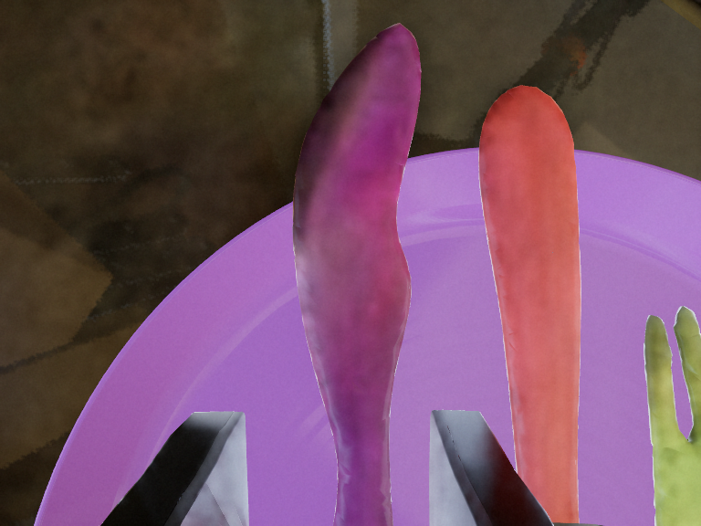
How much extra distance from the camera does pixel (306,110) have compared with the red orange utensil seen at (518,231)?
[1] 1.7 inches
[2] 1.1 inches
2
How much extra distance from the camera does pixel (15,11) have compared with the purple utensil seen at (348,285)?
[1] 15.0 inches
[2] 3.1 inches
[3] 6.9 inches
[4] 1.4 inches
4
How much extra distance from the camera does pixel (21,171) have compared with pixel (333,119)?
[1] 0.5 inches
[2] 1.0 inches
2
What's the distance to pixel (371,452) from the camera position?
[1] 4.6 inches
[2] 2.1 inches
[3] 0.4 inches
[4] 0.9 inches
1
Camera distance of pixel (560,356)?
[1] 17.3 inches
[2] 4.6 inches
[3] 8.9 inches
2
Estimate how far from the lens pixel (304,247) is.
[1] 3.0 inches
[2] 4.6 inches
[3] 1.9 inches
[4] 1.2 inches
2
